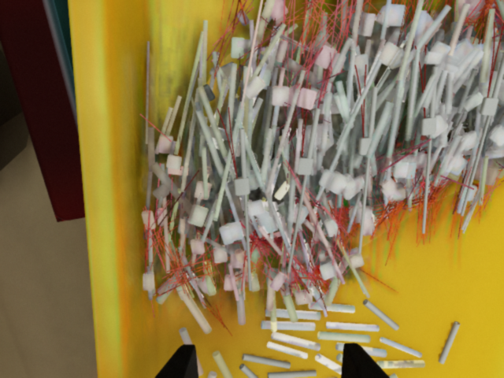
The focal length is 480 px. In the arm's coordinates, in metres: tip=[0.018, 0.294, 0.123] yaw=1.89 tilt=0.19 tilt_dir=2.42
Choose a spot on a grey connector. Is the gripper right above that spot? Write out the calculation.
Grey connector: pixel (243, 190)
Going straight down, the gripper lands at: (221, 184)
Offset right in the image ≈ 0.008 m
Offset up in the image ≈ 0.005 m
Image right, in the arm's axes = (cos(yaw), sin(yaw)) = (cos(1.89), sin(1.89)) = (-0.314, 0.949)
Image up, in the arm's axes = (-sin(yaw), cos(yaw)) = (-0.949, -0.314)
Move = offset right × image right + offset up × image up = 0.008 × (-0.314, 0.949) + 0.005 × (-0.949, -0.314) = (-0.007, 0.006) m
Target = tip + move = (0.018, 0.294) + (-0.007, 0.006) = (0.011, 0.300) m
Length of the move = √((-0.007)² + 0.006²) = 0.009 m
Lined up (within 0.02 m)? 0.009 < 0.02, so yes
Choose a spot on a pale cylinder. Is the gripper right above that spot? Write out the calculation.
Pale cylinder: pixel (346, 309)
Going straight down, the gripper lands at: (221, 184)
Offset right in the image ≈ 0.064 m
Offset up in the image ≈ -0.075 m
Image right, in the arm's axes = (cos(yaw), sin(yaw)) = (cos(1.89), sin(1.89)) = (-0.314, 0.949)
Image up, in the arm's axes = (-sin(yaw), cos(yaw)) = (-0.949, -0.314)
Move = offset right × image right + offset up × image up = 0.064 × (-0.314, 0.949) + (-0.075) × (-0.949, -0.314) = (0.051, 0.084) m
Target = tip + move = (0.018, 0.294) + (0.051, 0.084) = (0.069, 0.378) m
Length of the move = √(0.051² + 0.084²) = 0.098 m
Lined up (within 0.02 m)? 0.098 ≥ 0.02, so no
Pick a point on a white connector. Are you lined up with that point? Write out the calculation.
White connector: pixel (306, 170)
Going straight down, the gripper lands at: (221, 184)
Offset right in the image ≈ 0.034 m
Offset up in the image ≈ 0.011 m
Image right, in the arm's axes = (cos(yaw), sin(yaw)) = (cos(1.89), sin(1.89)) = (-0.314, 0.949)
Image up, in the arm's axes = (-sin(yaw), cos(yaw)) = (-0.949, -0.314)
Move = offset right × image right + offset up × image up = 0.034 × (-0.314, 0.949) + 0.011 × (-0.949, -0.314) = (-0.021, 0.029) m
Target = tip + move = (0.018, 0.294) + (-0.021, 0.029) = (-0.003, 0.323) m
Length of the move = √((-0.021)² + 0.029²) = 0.036 m
Lined up (within 0.02 m)? 0.036 ≥ 0.02, so no
